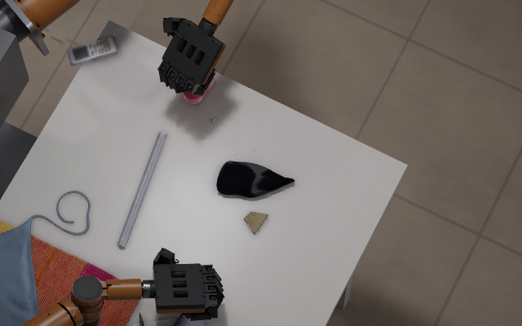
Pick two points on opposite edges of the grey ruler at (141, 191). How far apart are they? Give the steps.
Physical size ≈ 33.0 cm
Opposite edges: (121, 246), (164, 131)
Size in the image = √((164 − 121)² + (246 − 131)²) = 123 px
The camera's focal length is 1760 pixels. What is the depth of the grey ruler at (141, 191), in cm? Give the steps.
Distance from the camera = focal length × physical size ÷ size in the image = 1760 × 33.0 ÷ 123 = 472.2 cm
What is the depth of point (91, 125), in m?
4.604
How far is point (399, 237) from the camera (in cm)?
554.7
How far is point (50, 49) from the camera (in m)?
5.779
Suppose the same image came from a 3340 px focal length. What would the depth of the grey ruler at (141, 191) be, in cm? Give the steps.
Distance from the camera = focal length × physical size ÷ size in the image = 3340 × 33.0 ÷ 123 = 896.1 cm
